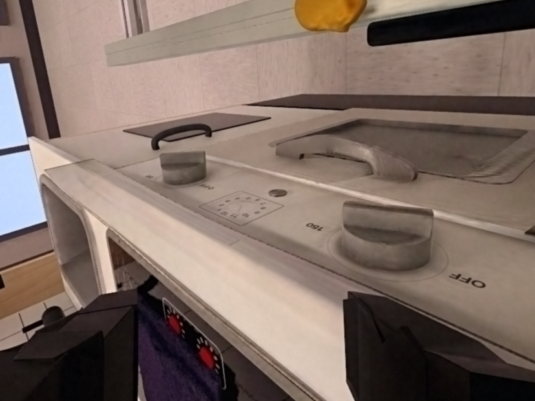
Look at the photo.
Along the direction of approach, how far does the stove knob located at x=396, y=248 lie ahead of the tips?
1. 5.5 centimeters 2. 9.0 centimeters
Answer: 1
How would you describe where the surface at x=383, y=197 is, relative to the fingers, on all three gripper axes?
1. 9.5 centimeters right, 2.8 centimeters up and 12.3 centimeters forward 2. 9.5 centimeters right, 2.8 centimeters down and 12.3 centimeters forward 3. 9.5 centimeters left, 2.8 centimeters up and 12.3 centimeters forward 4. 9.5 centimeters left, 2.8 centimeters down and 12.3 centimeters forward
Answer: 1
As the gripper's camera sees it, which way, up or down, to aim at the stove knob located at x=396, y=248?
1. down 2. up
Answer: 2
Along the approach direction, how far is the surface at x=262, y=211 past the fingertips?
1. 27.7 centimeters 2. 6.1 centimeters 3. 59.0 centimeters 4. 13.0 centimeters
Answer: 4
What's the distance from the claw tips to the surface at x=358, y=160?
1. 2.3 centimeters 2. 23.0 centimeters 3. 10.8 centimeters 4. 5.0 centimeters
Answer: 2
Up or down, and how much, to bring the fingers in line with the surface at x=262, y=211 in the wrist camera picture?
Answer: 1.8 centimeters up
What left-right shift would put the TCP in line with the stove knob located at x=396, y=248?
1. 6.9 centimeters right 2. 6.9 centimeters left
Answer: 1
The surface at x=262, y=211 on the left side of the tool?
1. Yes 2. No
Answer: 2
